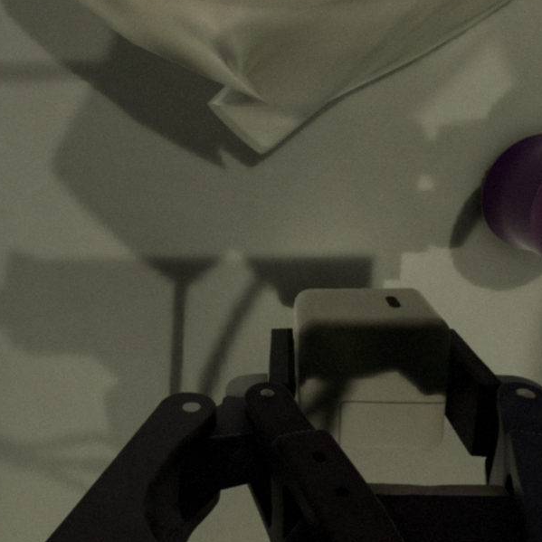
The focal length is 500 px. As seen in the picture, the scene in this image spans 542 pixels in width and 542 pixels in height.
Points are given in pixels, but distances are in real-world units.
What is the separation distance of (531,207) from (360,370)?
0.262 feet

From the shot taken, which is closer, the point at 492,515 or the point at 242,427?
the point at 492,515

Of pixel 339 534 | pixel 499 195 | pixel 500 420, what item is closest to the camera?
pixel 339 534

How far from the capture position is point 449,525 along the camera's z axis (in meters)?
0.088

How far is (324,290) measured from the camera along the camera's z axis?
0.539 feet

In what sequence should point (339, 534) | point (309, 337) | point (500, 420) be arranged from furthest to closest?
point (309, 337)
point (500, 420)
point (339, 534)

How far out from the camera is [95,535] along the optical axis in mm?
82

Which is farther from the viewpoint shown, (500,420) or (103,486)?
(500,420)

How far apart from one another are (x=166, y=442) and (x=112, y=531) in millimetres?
23

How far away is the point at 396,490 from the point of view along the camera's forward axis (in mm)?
97

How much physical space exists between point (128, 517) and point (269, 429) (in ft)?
0.111

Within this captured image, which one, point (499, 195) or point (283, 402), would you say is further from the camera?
point (499, 195)

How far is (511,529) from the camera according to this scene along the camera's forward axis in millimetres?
87

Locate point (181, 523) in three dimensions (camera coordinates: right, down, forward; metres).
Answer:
(-0.020, 0.056, 0.109)

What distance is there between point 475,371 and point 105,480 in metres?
0.099

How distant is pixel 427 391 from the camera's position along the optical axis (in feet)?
0.486

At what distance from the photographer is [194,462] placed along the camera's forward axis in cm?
11.7

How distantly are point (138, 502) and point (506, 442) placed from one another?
0.245 feet

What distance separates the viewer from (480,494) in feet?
0.315

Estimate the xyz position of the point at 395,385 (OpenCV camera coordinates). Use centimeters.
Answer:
(3.6, 3.4, 14.8)

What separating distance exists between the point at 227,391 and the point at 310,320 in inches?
1.21

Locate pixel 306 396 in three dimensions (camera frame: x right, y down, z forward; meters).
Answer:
(0.010, 0.037, 0.149)

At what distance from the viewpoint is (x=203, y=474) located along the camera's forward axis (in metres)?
0.120
